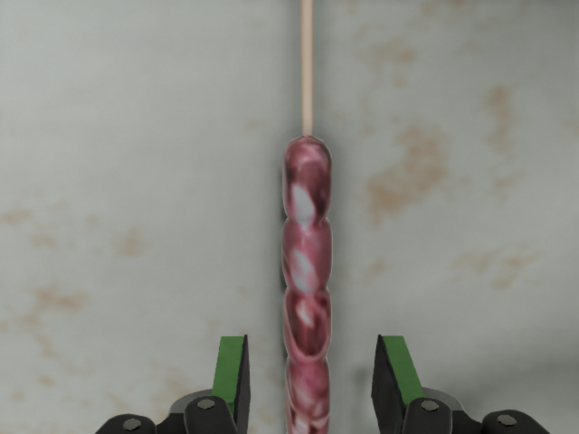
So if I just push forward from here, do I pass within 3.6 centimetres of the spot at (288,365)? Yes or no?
Yes
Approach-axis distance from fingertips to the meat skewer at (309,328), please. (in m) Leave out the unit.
0.019
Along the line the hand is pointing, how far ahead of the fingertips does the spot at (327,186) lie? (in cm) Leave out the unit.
2.2
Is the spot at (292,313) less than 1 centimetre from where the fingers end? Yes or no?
No
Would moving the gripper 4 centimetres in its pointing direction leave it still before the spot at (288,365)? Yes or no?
No
